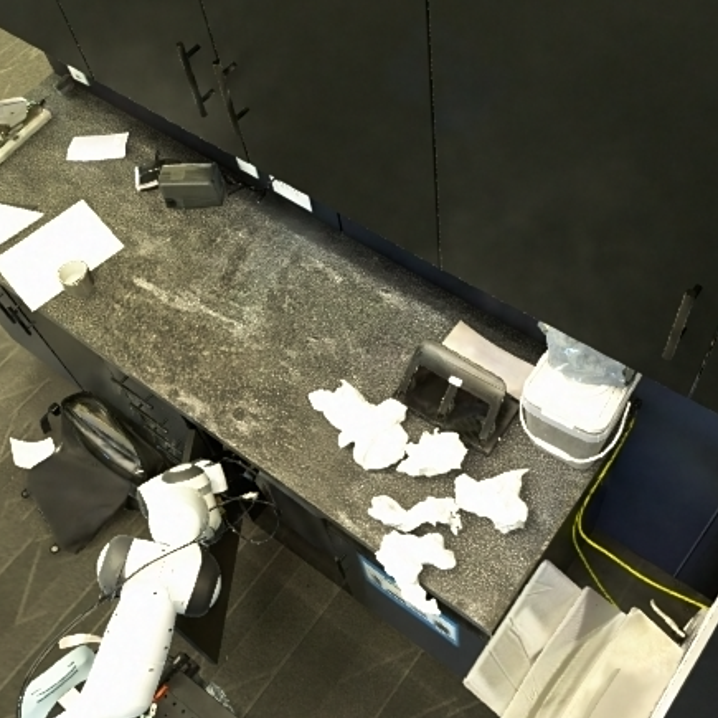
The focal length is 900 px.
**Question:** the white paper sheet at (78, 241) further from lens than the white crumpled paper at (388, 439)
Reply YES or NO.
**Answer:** YES

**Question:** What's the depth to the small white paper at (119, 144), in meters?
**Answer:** 2.60

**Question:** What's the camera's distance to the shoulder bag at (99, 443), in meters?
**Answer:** 2.88

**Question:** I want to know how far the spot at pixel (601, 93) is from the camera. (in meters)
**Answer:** 0.97

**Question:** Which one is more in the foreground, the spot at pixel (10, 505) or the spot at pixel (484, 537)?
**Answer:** spot at pixel (484, 537)

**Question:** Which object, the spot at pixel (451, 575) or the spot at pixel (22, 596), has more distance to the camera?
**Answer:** spot at pixel (22, 596)

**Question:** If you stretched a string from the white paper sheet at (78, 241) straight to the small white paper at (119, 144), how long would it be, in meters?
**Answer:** 0.34

